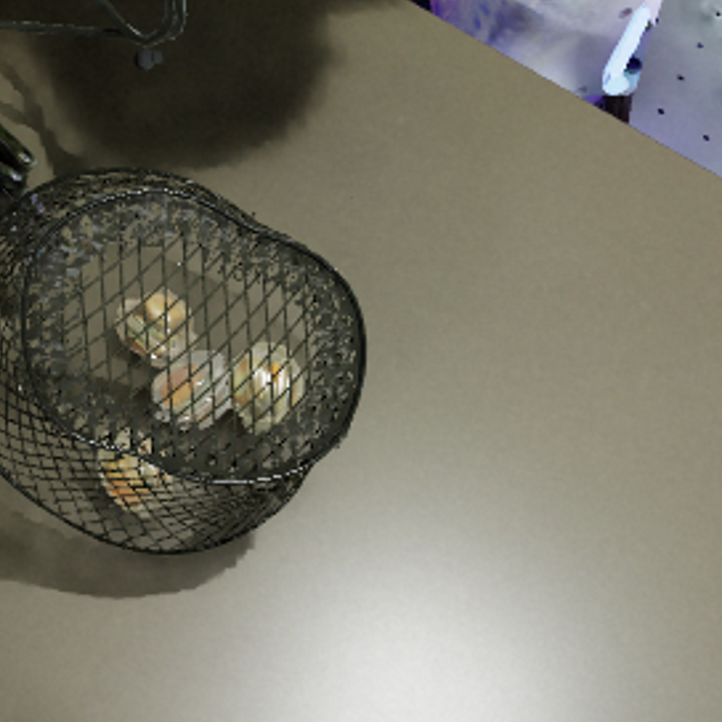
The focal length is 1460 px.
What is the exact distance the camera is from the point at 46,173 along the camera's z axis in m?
0.80

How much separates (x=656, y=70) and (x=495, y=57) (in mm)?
289

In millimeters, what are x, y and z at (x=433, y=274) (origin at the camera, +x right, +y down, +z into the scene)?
(41, -48, 815)

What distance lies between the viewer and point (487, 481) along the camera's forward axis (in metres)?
0.77

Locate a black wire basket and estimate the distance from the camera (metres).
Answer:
(298, 253), 0.643 metres

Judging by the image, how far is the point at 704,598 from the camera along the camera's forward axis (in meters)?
0.76

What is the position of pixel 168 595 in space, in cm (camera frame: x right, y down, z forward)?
(-9.3, 11.3, 70.9)

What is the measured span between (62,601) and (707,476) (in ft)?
1.14

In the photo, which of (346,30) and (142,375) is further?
(346,30)

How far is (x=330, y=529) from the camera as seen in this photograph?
0.74m

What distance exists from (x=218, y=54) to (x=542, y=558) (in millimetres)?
346

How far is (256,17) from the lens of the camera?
2.854 feet

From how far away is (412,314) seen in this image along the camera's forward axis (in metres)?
0.80

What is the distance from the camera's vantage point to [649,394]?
80.7cm

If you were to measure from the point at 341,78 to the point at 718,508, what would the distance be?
32.8 centimetres

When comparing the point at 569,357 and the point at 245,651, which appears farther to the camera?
the point at 569,357

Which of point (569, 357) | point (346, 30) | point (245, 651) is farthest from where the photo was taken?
point (346, 30)

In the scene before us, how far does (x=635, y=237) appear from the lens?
85.1cm
